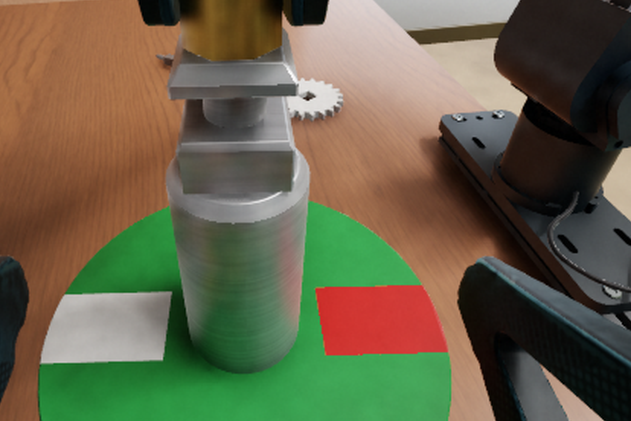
**Question:** Is the gripper going to be short of the spot at pixel 518,49 even after moving 9 cm in the direction it points?
[A] Yes
[B] No
**Answer:** A

**Question:** After going 10 cm forward, am I still short of the spot at pixel 467,115?
[A] Yes
[B] No
**Answer:** A

**Question:** In the left-right direction, how far is the spot at pixel 518,49 from the fingers?
[A] 16.5 cm to the left
[B] 16.5 cm to the right
**Answer:** B

**Question:** The spot at pixel 467,115, relative to the gripper: left side or right side?
[A] left
[B] right
**Answer:** B

